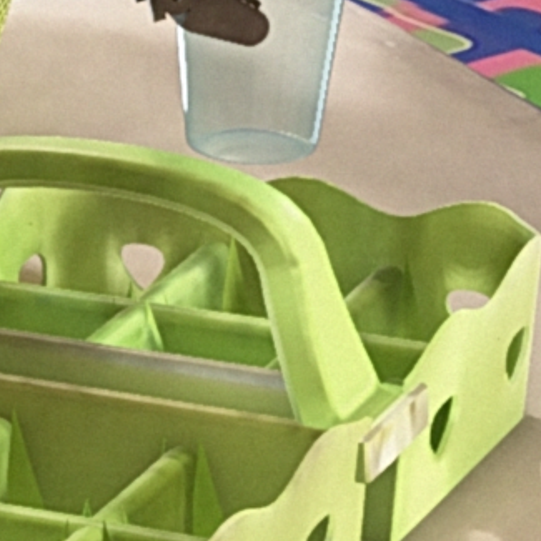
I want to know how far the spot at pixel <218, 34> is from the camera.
1.50 meters

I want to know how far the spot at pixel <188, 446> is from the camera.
1.47 meters

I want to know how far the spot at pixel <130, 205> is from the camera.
1.65 meters

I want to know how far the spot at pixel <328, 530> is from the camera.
1.44 meters

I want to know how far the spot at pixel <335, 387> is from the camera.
1.45 meters

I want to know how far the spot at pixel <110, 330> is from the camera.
1.57 meters

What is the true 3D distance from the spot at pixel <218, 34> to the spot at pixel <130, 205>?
0.16 meters

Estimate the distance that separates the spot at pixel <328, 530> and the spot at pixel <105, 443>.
0.09 meters

